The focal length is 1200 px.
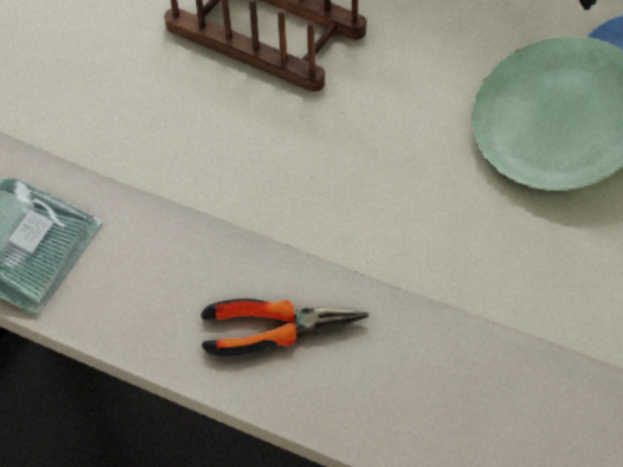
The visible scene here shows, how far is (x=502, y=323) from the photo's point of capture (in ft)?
3.894

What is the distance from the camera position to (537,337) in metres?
1.177

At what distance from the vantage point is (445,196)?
128.0cm

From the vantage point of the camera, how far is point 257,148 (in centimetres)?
132.5

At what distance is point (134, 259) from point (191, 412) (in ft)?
2.665

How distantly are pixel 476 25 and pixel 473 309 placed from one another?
397 mm

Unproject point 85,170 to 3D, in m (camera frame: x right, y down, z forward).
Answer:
(-0.248, -0.069, 1.315)

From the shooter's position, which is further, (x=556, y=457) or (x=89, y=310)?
(x=89, y=310)

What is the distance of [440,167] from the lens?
1.303m

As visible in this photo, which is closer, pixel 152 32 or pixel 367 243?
pixel 367 243

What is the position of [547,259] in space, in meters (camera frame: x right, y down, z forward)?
(0.240, 0.026, 1.230)

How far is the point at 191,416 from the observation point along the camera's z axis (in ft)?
6.577

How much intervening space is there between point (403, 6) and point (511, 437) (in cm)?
57.4

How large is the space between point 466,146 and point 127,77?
40.0 centimetres

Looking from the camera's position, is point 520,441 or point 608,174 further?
point 608,174

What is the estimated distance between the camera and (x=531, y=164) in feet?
4.247

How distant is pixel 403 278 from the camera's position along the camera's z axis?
1.220 m
